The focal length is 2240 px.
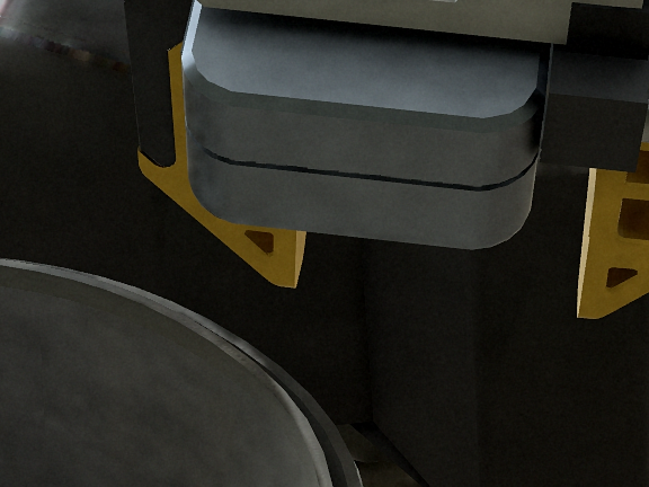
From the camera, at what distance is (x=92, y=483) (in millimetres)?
605

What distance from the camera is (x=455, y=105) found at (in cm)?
25.1

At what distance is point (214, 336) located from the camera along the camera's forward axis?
0.555m

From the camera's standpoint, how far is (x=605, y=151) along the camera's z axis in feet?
0.840

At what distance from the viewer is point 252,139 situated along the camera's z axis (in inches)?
10.10

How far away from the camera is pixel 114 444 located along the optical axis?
23.37 inches

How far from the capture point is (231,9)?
256mm

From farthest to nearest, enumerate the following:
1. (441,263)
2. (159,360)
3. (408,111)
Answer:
(441,263) → (159,360) → (408,111)

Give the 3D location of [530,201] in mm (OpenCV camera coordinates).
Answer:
(25, -5, 267)

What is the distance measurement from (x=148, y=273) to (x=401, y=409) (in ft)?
0.289

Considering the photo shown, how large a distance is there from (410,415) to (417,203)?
428mm

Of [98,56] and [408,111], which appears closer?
[408,111]

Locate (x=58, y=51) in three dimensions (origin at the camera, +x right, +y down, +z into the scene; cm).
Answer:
(-7.8, -5.6, 65.8)

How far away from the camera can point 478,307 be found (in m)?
0.638

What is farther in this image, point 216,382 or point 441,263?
point 441,263

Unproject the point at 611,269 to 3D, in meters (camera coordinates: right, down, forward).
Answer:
(0.046, 0.004, 0.363)

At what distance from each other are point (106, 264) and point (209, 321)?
0.128 metres

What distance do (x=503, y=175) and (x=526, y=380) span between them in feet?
1.296

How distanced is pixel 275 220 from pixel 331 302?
16.41 inches

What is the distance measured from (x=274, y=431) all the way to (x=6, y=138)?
0.606 ft

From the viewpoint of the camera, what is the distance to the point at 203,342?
0.555m

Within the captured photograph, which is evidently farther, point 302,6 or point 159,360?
point 159,360

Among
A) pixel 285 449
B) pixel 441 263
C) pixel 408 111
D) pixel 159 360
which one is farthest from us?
pixel 441 263
